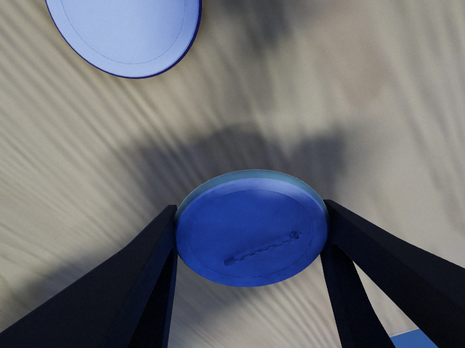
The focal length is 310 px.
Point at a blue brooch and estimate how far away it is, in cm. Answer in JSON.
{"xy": [265, 212], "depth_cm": 9.3}
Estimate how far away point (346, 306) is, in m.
0.09
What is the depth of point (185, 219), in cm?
9.3
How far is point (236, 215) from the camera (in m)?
0.09
